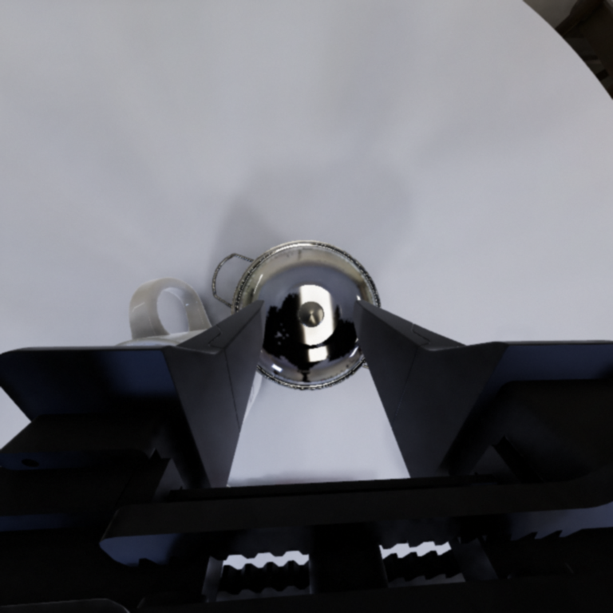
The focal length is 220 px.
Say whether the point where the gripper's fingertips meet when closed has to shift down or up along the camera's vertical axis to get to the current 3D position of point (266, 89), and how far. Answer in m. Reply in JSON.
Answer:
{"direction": "up", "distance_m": 0.216}

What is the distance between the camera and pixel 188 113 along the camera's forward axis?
212 millimetres

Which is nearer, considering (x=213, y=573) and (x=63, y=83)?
(x=213, y=573)

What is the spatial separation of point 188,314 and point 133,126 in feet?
0.621

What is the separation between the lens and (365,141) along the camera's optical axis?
8.74 inches

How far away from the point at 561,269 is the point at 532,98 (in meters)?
0.186

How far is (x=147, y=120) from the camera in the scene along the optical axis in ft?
0.687

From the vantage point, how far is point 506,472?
4.1cm

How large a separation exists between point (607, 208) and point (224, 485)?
0.415 metres

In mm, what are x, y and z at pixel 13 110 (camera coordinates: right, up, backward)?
(-268, 179, -202)

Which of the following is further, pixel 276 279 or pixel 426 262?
pixel 426 262

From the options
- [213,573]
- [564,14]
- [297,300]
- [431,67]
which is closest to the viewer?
[213,573]

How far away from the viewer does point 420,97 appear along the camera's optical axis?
0.749ft

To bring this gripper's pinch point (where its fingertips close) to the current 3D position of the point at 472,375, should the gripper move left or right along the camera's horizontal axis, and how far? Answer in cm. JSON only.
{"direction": "right", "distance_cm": 3.4}

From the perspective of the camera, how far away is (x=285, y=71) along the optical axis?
22.1 cm

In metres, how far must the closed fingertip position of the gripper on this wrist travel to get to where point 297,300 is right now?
0.021

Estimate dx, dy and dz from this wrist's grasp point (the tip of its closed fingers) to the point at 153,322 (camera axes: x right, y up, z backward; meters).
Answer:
(-0.083, -0.007, -0.004)

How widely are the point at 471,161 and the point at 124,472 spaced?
329 millimetres

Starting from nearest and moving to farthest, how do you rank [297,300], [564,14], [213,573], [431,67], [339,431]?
[213,573], [297,300], [339,431], [431,67], [564,14]

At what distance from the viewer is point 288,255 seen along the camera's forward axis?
13.7 cm

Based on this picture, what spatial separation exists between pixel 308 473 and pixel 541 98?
45.3cm

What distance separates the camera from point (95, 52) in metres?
0.210

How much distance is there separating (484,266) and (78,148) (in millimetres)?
405

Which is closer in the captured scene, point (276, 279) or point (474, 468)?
point (474, 468)

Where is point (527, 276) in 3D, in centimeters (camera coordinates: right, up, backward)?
(22.6, 3.1, -22.5)

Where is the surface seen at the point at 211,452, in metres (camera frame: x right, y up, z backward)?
(-0.024, -0.038, -0.057)

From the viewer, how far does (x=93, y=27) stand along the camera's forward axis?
21.1 centimetres
